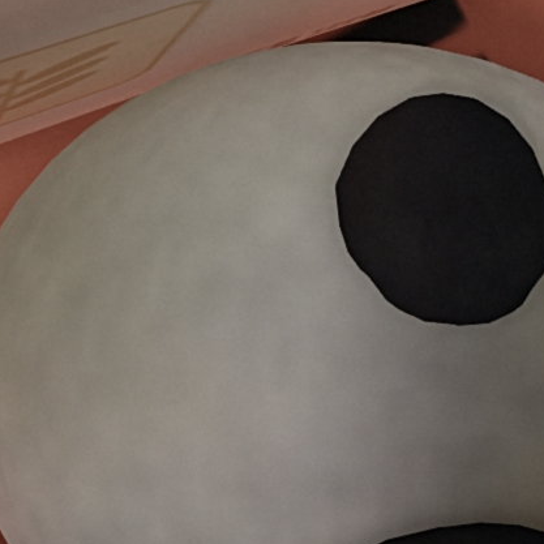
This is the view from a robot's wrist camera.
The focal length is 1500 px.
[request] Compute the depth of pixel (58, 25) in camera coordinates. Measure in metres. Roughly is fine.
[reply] 0.09
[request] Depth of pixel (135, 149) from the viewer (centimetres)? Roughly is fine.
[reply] 10
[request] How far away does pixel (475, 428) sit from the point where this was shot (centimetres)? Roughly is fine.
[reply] 8
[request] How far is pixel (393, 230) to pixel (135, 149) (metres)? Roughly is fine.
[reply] 0.02
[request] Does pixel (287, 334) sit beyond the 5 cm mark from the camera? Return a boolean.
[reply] true
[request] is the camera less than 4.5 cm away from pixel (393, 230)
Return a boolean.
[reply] false
